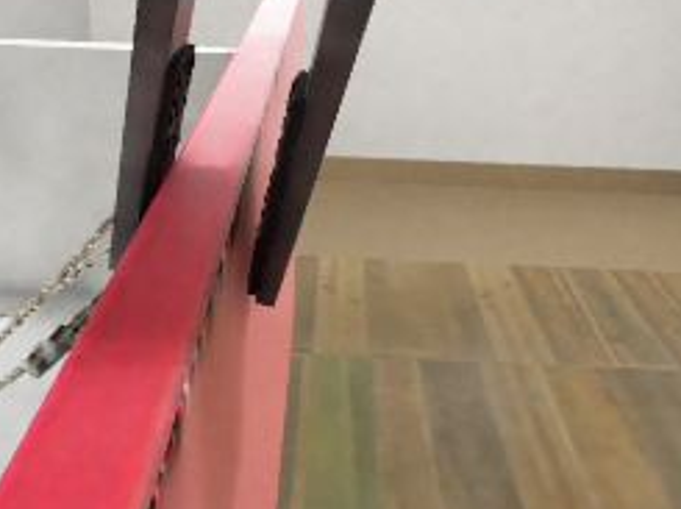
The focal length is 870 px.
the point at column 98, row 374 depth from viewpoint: 0.107 meters
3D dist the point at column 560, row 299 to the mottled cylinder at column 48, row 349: 1.974 meters
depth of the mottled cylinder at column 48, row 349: 0.206 meters
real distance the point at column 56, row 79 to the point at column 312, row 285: 1.590 meters
